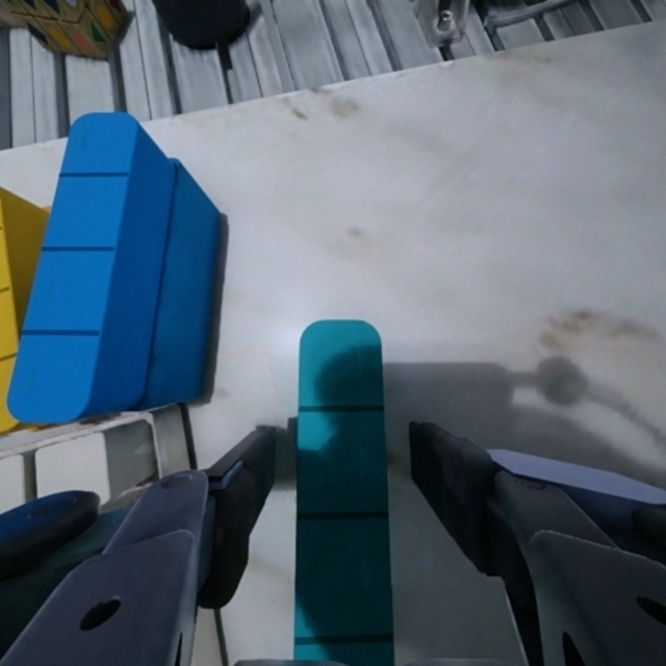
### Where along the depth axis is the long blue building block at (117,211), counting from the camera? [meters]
I'd say 0.077 m.

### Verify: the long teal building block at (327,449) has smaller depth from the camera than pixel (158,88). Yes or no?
yes

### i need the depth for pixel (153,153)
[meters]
Its depth is about 0.090 m.

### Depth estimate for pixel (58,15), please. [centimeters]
It's about 14.4 cm away.

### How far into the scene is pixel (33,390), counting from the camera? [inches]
Close to 2.7 in.

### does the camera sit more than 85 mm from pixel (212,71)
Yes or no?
yes

